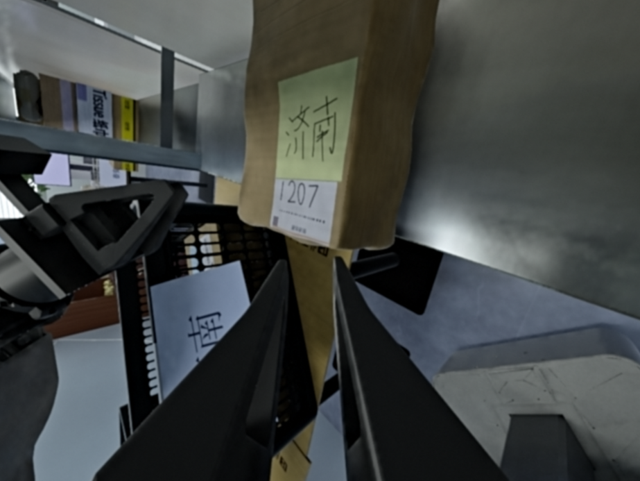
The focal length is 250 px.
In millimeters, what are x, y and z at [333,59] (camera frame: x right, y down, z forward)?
(10, -120, 160)

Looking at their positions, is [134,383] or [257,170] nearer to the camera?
[257,170]

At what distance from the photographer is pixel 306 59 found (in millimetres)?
174

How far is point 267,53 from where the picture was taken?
203 millimetres

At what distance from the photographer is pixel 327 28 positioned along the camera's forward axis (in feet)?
0.52

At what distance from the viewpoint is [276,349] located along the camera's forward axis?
3.68 inches

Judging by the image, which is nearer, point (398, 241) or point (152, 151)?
point (152, 151)

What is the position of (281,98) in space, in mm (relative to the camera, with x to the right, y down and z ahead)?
(-30, -116, 198)

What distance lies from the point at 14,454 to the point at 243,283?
26.0 centimetres

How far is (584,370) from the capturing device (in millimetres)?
590

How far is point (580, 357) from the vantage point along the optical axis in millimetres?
593

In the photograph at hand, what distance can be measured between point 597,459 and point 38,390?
106.6 cm

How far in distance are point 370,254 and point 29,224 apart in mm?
1169

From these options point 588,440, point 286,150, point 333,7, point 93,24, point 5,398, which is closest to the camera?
point 333,7

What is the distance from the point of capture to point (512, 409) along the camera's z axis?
2.279 ft

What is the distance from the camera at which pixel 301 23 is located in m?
0.17

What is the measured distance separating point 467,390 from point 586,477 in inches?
10.34
